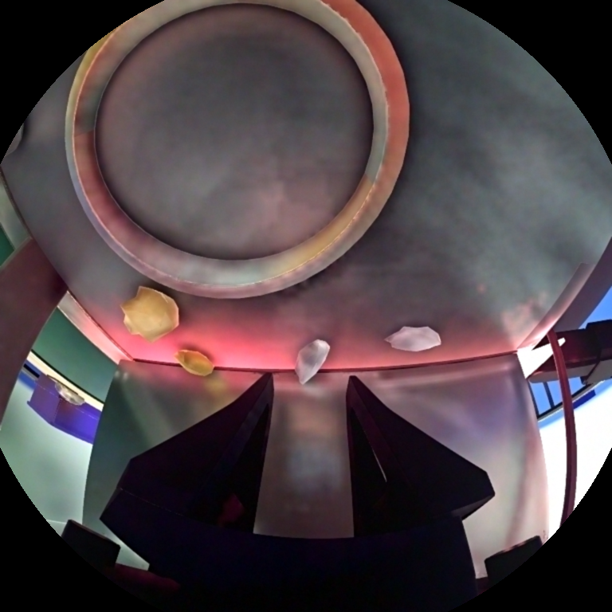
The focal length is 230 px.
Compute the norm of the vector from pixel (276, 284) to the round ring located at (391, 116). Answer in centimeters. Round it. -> Roughly 5 centimeters in a straight line.
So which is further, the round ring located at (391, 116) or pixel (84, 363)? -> The more distant is pixel (84, 363).
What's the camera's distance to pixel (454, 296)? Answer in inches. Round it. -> Somewhere near 3 inches.
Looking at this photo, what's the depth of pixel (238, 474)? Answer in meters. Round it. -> I'd estimate 0.07 meters.
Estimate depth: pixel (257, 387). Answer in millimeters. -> Pixel (257, 387) sits about 83 millimeters away.
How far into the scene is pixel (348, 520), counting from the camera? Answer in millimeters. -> Its depth is about 73 millimeters.
